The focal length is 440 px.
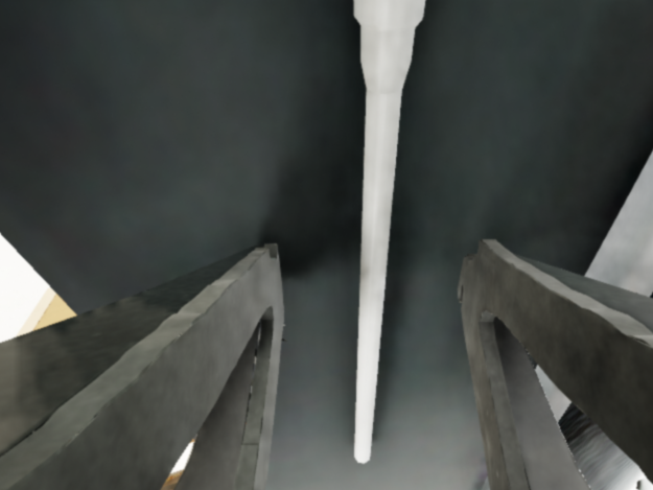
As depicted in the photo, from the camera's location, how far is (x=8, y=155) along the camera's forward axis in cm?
6.9

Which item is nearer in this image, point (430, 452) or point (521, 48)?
point (521, 48)

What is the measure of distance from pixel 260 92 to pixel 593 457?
88 mm

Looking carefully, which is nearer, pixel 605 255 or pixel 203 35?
pixel 203 35

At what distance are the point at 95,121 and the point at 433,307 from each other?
0.238 ft

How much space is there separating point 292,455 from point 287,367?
3.7 cm

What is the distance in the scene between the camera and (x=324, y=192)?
7.7 cm

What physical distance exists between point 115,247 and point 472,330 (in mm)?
64

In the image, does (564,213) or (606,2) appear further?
(564,213)

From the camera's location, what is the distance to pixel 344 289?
0.09m

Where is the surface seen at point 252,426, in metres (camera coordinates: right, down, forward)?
(-0.011, 0.026, 0.064)

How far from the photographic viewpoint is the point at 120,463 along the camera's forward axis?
27mm

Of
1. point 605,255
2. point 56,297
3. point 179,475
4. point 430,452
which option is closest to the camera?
point 605,255

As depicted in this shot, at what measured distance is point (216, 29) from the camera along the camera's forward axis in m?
0.06

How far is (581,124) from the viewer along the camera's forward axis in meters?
0.07

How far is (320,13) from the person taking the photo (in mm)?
61

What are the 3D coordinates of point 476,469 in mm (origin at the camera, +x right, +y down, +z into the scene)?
(49, 73, 139)

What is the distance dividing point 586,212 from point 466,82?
0.129ft

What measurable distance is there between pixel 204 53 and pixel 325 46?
0.057 ft

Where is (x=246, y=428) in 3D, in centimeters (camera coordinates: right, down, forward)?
(-1.2, 2.7, 6.4)

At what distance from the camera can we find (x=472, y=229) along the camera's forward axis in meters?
0.09

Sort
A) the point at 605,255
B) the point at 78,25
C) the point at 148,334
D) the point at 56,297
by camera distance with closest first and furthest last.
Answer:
1. the point at 148,334
2. the point at 78,25
3. the point at 605,255
4. the point at 56,297

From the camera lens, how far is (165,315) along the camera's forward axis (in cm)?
4.0
